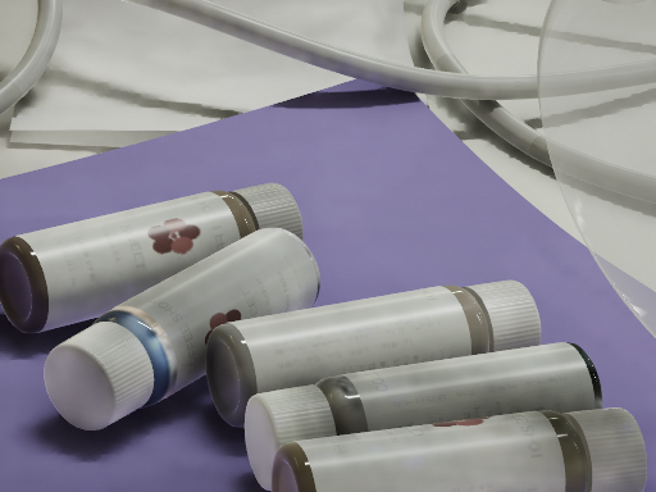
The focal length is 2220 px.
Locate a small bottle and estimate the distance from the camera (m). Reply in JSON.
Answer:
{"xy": [177, 310], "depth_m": 0.503}

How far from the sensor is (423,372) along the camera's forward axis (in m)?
0.482

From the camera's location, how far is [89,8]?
72.6cm

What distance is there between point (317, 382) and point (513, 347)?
0.052 metres

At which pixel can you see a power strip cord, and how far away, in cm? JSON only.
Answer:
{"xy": [472, 91], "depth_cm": 65.9}

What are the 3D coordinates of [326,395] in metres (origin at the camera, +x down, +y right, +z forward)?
(0.032, 0.000, 0.475)

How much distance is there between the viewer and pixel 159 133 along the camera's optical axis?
2.139ft

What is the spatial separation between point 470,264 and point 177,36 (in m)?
0.170

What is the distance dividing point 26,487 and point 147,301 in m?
0.053

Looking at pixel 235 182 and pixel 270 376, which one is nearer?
pixel 270 376

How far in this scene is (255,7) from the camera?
73.4 cm

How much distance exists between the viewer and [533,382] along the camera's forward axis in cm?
48.6

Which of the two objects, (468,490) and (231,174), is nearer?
(468,490)

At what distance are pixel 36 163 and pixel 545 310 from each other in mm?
157

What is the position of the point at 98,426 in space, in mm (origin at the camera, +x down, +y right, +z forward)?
(40, -51, 490)

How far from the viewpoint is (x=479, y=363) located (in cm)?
48.7

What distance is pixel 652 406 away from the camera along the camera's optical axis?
525mm

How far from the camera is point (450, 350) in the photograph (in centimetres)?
51.0

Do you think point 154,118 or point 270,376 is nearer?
point 270,376
